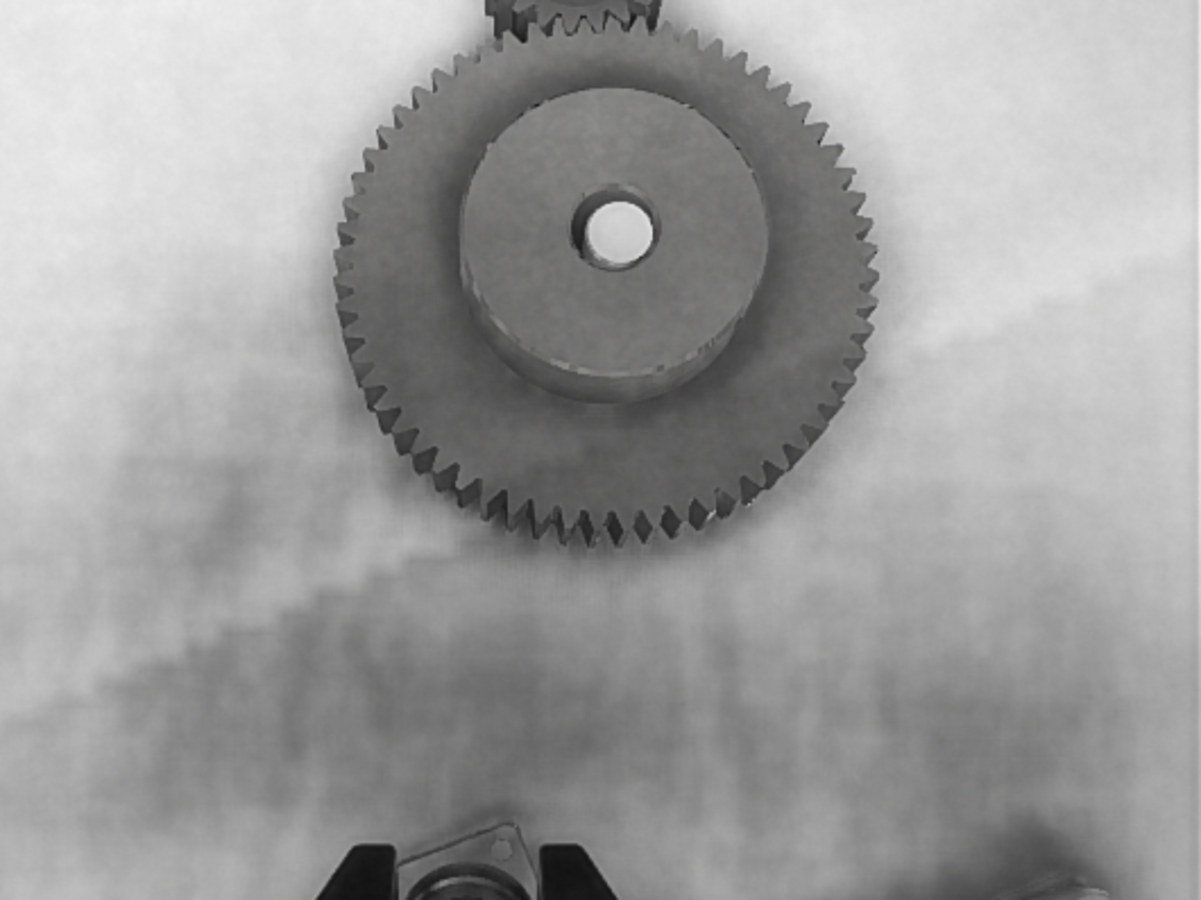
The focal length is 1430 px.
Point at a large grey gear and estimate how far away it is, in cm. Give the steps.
Pixel: (773, 336)
Edge pixels: (407, 106), (804, 454)
Size in pixels = sqrt((804 - 407)^2 + (454 - 106)^2) = 528 px
True size ≈ 6.1 cm
Distance = focal length * true size / size in pixels = 1430 * 6.1 / 528 = 16.5 cm
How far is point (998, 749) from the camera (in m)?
0.16
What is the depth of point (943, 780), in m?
0.16
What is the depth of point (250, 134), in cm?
17.8
